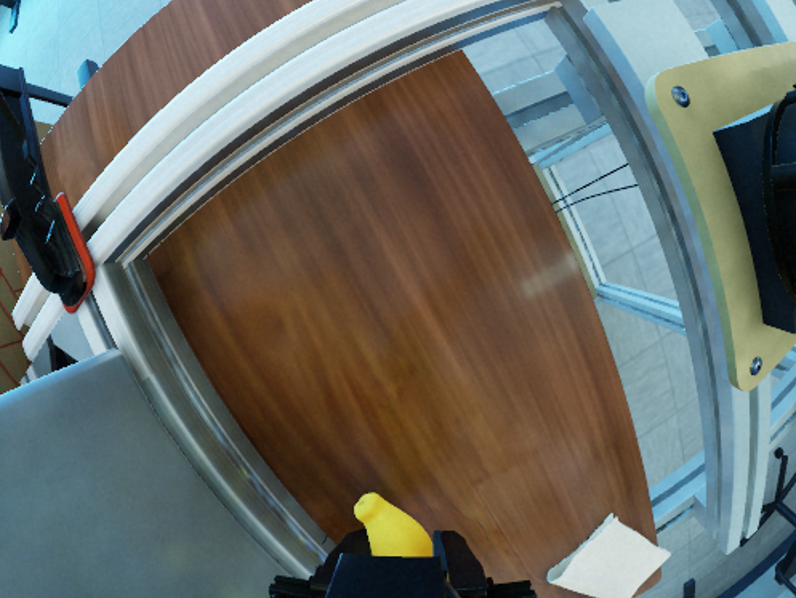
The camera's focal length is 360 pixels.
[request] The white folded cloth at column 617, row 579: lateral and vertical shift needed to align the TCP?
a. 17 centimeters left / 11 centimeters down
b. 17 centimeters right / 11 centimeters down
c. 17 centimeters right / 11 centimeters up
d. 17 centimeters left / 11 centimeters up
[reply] b
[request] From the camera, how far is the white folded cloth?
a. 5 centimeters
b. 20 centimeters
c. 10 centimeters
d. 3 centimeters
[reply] b
